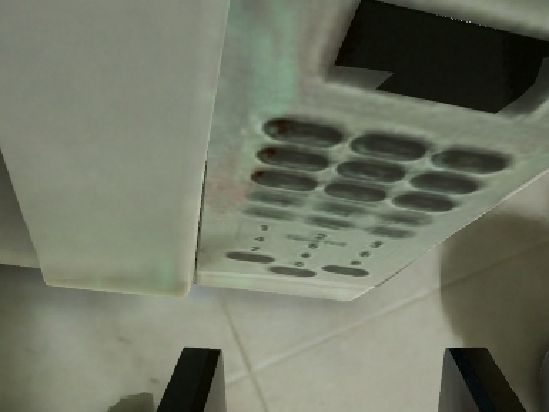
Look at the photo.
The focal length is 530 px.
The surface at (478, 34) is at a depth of 3 inches.
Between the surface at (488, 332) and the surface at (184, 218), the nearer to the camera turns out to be the surface at (184, 218).
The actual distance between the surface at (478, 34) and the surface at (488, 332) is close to 9 inches.
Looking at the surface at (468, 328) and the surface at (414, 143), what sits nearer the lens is the surface at (414, 143).
